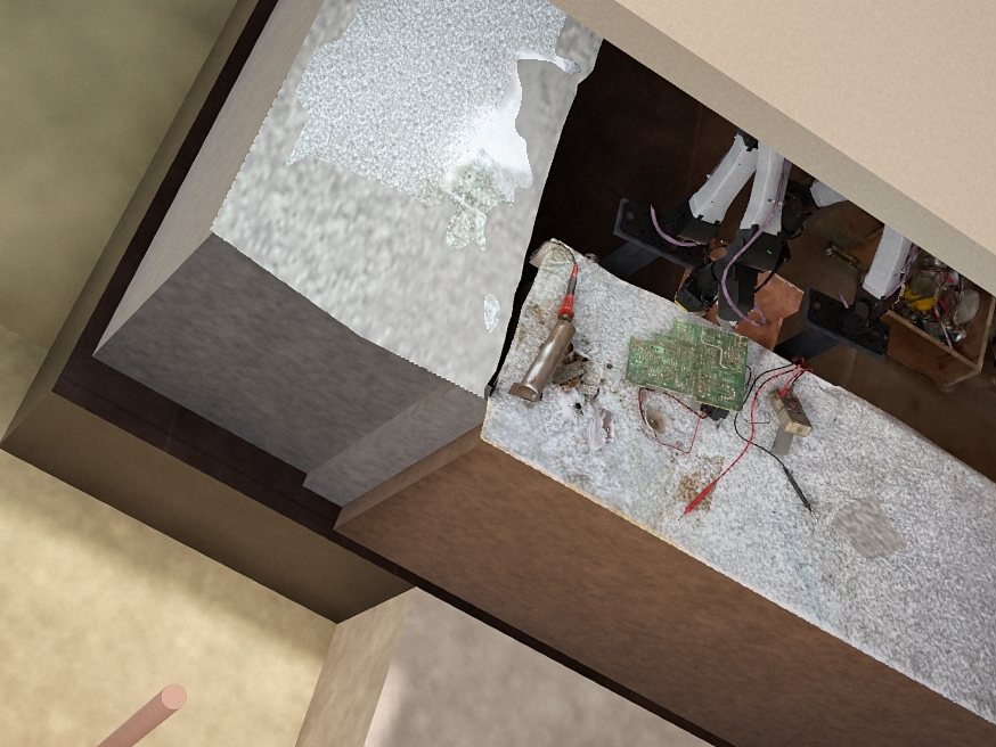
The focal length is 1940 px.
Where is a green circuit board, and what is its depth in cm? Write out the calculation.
Location: (712, 360)
Endpoints: (629, 349), (745, 383)
Apparent size = sqrt((745 - 629)**2 + (383 - 349)**2) = 121 px
True size ~ 23.7 cm
Depth = focal length * true size / apparent size = 1940 * 23.7 / 121 = 380.0 cm
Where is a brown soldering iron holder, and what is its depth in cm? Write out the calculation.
Location: (530, 387)
Endpoints: (522, 398), (571, 324)
Apparent size = sqrt((571 - 522)**2 + (398 - 324)**2) = 89 px
True size ~ 16.9 cm
Depth = focal length * true size / apparent size = 1940 * 16.9 / 89 = 368.4 cm
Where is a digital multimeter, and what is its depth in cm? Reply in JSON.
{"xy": [798, 426], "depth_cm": 380.6}
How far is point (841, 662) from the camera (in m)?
3.92
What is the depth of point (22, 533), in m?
4.28
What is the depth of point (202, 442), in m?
4.08
